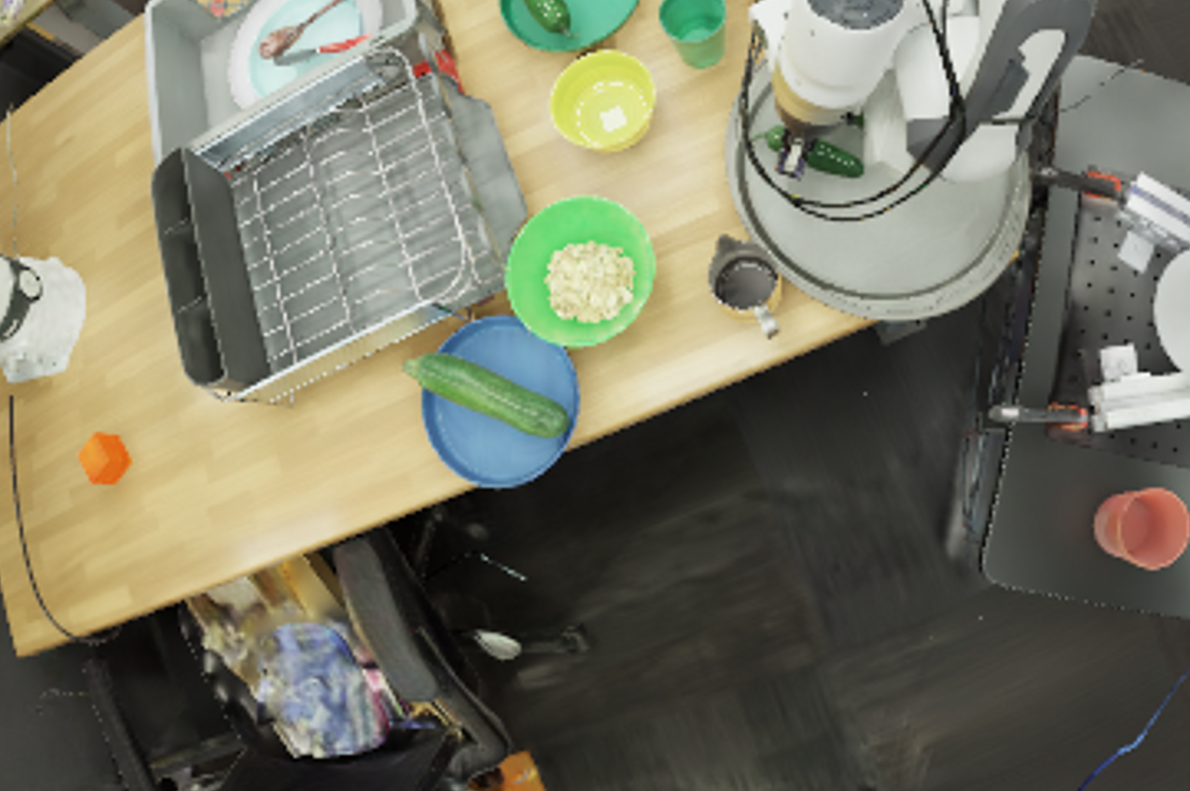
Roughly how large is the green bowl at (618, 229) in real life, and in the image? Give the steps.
Real size ~ 15.8 cm
Opposite edges: (581, 195), (581, 346)
Size in pixels = 346 - 195 = 151 px
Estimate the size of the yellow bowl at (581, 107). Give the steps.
Real size ~ 12.0 cm
Opposite edges: (550, 100), (655, 100)
Size in pixels = 655 - 550 = 105 px
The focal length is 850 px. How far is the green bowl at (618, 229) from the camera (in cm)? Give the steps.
Distance = focal length * real size / size in pixels = 850 * 15.8 / 151 = 88.9 cm
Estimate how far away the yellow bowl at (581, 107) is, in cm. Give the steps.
Distance = focal length * real size / size in pixels = 850 * 12.0 / 105 = 97.1 cm
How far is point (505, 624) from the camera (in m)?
1.63
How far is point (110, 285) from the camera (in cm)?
103.2
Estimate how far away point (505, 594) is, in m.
1.64
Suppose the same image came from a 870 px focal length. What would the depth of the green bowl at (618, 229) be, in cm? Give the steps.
Distance = focal length * real size / size in pixels = 870 * 15.8 / 151 = 91.0 cm
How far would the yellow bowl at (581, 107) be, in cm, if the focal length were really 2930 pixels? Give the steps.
Distance = focal length * real size / size in pixels = 2930 * 12.0 / 105 = 334.9 cm
